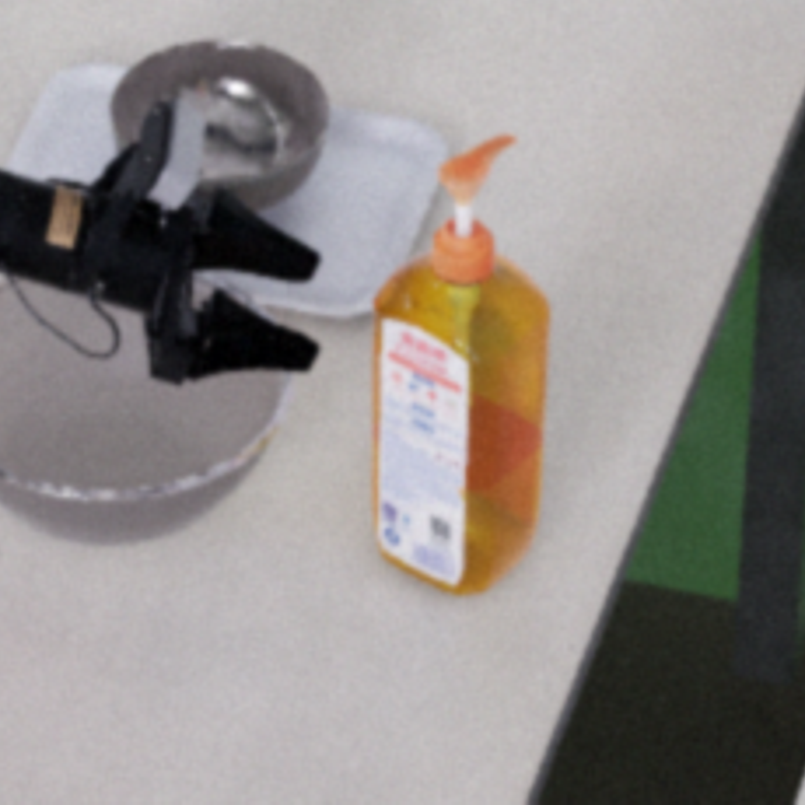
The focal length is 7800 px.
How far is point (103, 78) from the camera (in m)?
4.930
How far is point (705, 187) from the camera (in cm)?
486.6
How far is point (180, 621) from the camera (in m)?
4.550
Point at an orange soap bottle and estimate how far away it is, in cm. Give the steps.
Location: (467, 302)
Endpoints: (371, 364), (548, 364)
Span in pixels = 548 − 371 = 177 px
Physical span ≈ 10.2 cm
Distance = focal length × physical span / span in pixels = 7800 × 10.2 / 177 = 449.5 cm
